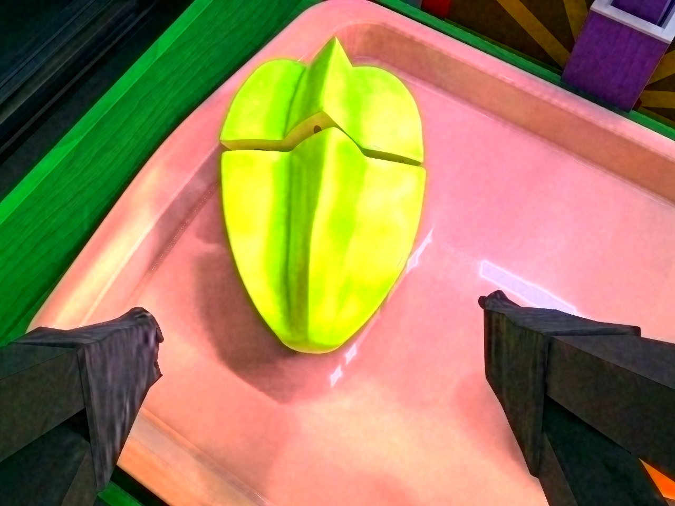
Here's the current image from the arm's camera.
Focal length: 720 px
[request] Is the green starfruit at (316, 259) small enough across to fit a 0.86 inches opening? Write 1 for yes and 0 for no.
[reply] 0
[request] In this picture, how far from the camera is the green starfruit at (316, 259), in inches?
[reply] about 6.1 inches
